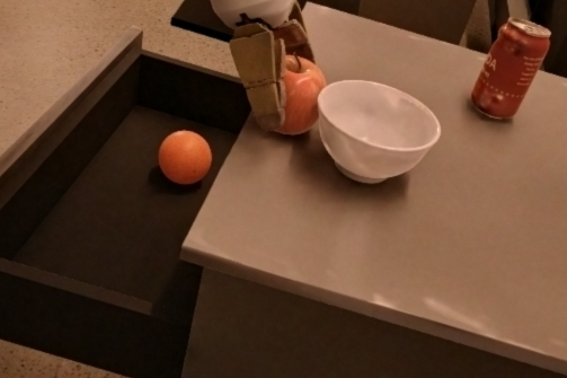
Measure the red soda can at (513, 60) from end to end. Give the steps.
Actual span: about 12.8 cm
Edge pixels: (486, 115), (532, 22)
Span in pixels = sqrt((532 - 486)^2 + (115 - 22)^2) = 104 px
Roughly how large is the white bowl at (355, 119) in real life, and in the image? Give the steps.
Actual span: about 12.3 cm
Edge pixels: (320, 132), (440, 132)
Span in pixels = 440 - 320 = 120 px
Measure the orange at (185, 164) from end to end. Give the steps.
Actual span: about 7.5 cm
Edge pixels: (185, 131), (185, 183)
Span in pixels = 183 - 131 = 52 px
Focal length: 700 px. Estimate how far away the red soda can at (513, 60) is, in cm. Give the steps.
Depth = focal length * actual span / span in pixels = 700 * 12.8 / 104 = 86.2 cm
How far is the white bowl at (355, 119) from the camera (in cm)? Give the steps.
Depth = focal length * actual span / span in pixels = 700 * 12.3 / 120 = 71.8 cm
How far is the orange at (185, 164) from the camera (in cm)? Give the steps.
Depth = focal length * actual span / span in pixels = 700 * 7.5 / 52 = 101.0 cm
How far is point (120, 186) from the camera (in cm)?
100.5
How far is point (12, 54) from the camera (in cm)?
242.9
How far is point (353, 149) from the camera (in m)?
0.678
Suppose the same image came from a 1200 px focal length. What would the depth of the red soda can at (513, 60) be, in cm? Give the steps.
Depth = focal length * actual span / span in pixels = 1200 * 12.8 / 104 = 147.7 cm
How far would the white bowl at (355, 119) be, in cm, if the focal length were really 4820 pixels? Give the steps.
Depth = focal length * actual span / span in pixels = 4820 * 12.3 / 120 = 494.1 cm
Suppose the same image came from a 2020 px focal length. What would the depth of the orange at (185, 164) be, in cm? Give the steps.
Depth = focal length * actual span / span in pixels = 2020 * 7.5 / 52 = 291.3 cm
